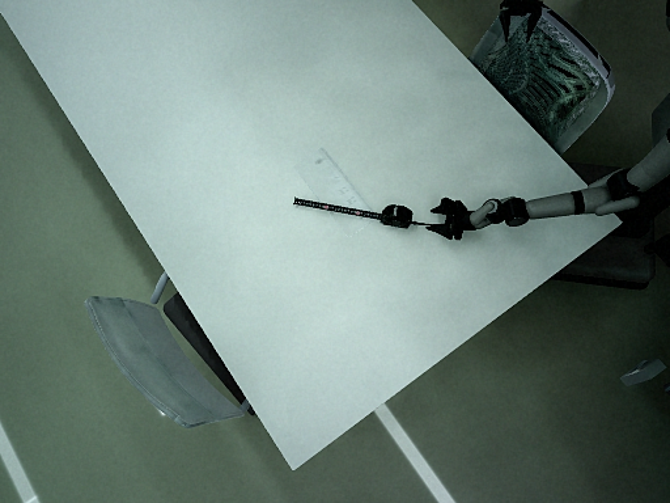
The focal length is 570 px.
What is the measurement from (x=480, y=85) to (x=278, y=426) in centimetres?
123.5

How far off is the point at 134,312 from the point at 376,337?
74.8 cm

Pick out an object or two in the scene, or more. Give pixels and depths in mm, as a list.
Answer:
- black rounded gadget [387,216]: 1666 mm

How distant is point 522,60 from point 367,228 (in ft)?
2.42

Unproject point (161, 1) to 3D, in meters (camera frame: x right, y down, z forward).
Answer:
(-0.616, -0.886, 2.031)

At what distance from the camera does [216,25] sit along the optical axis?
6.523ft

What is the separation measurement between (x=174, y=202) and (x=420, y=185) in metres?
0.77

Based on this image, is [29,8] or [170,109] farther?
[29,8]

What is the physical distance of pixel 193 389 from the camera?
1682 millimetres

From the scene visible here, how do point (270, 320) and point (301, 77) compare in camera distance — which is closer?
point (270, 320)

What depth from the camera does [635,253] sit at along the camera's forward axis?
2.21 metres

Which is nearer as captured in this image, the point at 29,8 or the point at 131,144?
the point at 131,144

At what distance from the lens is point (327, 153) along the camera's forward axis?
181.5cm

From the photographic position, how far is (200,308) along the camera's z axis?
1.69 metres

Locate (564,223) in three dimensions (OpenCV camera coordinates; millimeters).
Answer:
(686, -84, 1707)

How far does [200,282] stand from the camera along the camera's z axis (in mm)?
1710

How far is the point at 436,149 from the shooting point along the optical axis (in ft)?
5.91

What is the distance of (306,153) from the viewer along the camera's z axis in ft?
5.97
